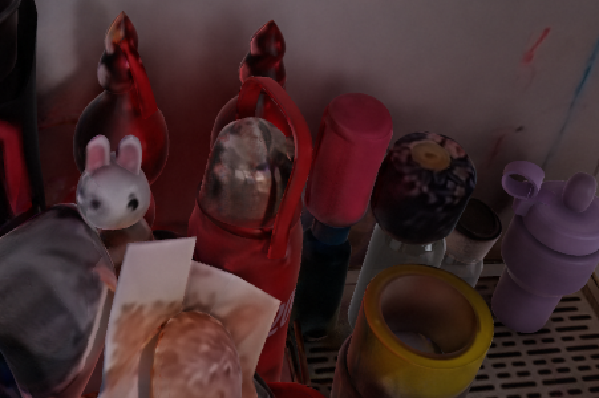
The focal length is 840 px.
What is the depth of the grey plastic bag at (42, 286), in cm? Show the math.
True size ≈ 11.3 cm
Edges: (10, 231), (92, 369)
Size in the image = √((92 − 10)² + (369 − 231)²) = 161 px
Depth = focal length × true size ÷ size in the image = 840 × 11.3 ÷ 161 = 59.0 cm
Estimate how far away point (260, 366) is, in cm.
68.0
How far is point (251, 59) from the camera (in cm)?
64.8
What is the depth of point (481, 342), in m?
0.64
